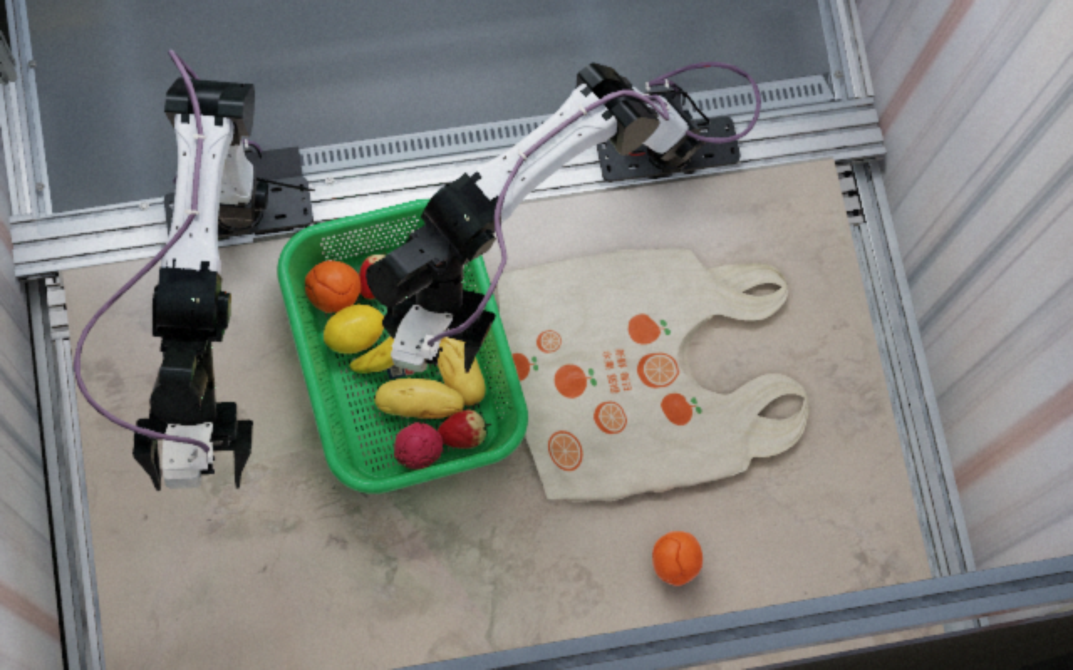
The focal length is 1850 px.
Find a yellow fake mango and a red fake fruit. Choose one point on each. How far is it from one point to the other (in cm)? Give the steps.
Yellow fake mango: pixel (398, 394), depth ≈ 246.9 cm
Red fake fruit: pixel (473, 427), depth ≈ 245.5 cm
Gap in the image plane ≈ 11.0 cm
Depth gap = 246.9 - 245.5 = 1.4 cm
Total distance = sqrt(gap in the image plane^2 + depth gap^2) = sqrt(11.0^2 + 1.4^2) = 11.1 cm
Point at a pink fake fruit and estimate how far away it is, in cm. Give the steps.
Position in the image: (409, 443)
Edges: (400, 463), (435, 429)
Apparent span = sqrt((435 - 400)^2 + (463 - 429)^2) = 49 px
True span ≈ 6.5 cm
Depth = focal length * true span / apparent span = 1850 * 6.5 / 49 = 245.4 cm
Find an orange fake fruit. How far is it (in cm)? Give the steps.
Position in the image: (681, 560)
Edges: (677, 531), (677, 585)
Apparent span = 585 - 531 = 54 px
True span ≈ 7.1 cm
Depth = focal length * true span / apparent span = 1850 * 7.1 / 54 = 243.2 cm
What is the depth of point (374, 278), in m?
2.18
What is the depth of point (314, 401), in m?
2.40
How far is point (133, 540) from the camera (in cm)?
243.9
